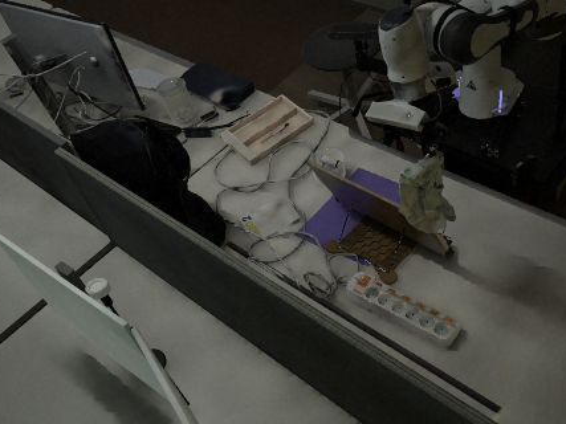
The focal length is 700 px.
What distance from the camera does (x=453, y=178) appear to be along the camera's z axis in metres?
2.130

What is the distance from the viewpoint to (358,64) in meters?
2.308

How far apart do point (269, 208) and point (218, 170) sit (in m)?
0.291

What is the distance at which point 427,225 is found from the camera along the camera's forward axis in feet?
5.373

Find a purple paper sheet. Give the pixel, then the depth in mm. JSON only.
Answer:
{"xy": [330, 220], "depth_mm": 2121}

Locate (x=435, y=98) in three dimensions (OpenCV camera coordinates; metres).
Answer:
(0.513, -0.381, 2.350)

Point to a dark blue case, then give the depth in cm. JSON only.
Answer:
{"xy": [220, 88], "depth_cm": 263.8}

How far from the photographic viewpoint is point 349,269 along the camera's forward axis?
77.87 inches

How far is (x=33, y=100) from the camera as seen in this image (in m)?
2.978

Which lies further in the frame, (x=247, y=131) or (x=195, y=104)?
(x=195, y=104)

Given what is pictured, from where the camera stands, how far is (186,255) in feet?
5.705

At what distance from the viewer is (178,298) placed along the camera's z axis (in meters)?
2.047

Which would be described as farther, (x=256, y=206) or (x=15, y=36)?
(x=15, y=36)

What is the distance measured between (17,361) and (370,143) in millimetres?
1270

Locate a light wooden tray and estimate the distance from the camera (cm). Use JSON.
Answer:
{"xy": [243, 138], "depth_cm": 246.1}

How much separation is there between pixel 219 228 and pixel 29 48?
1.191 meters

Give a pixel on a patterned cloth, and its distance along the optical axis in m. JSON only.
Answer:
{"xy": [418, 211], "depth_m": 1.612}

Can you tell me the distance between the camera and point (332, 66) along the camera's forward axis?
3.089 m

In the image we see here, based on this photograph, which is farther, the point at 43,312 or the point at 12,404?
the point at 43,312

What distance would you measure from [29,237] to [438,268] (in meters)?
1.360

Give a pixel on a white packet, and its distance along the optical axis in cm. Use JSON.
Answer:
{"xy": [269, 213], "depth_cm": 219.8}

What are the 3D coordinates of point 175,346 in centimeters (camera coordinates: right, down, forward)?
(-29.4, 36.9, 193.2)

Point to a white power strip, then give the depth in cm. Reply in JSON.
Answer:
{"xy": [438, 325], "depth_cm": 175.5}
